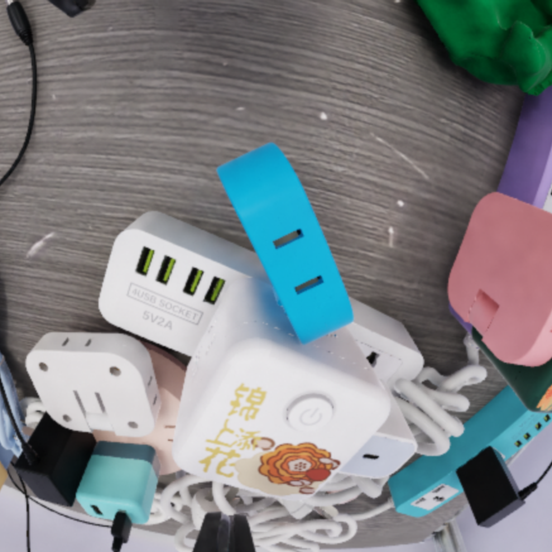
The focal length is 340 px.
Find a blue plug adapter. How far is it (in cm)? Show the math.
Location: (281, 224)
Endpoints: (259, 256), (320, 228)
Apparent size = √((320 − 259)² + (256 − 228)²) = 67 px
True size ≈ 1.6 cm
Distance from the camera = focal length × true size / apparent size = 340 × 1.6 / 67 = 8.1 cm
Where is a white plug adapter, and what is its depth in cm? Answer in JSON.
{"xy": [72, 382], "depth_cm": 14.9}
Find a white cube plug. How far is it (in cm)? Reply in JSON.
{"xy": [249, 421], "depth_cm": 9.3}
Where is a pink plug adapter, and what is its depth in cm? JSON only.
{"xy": [526, 246], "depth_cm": 9.4}
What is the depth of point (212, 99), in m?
0.132
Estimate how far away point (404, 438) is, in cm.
12.3
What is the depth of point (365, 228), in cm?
15.7
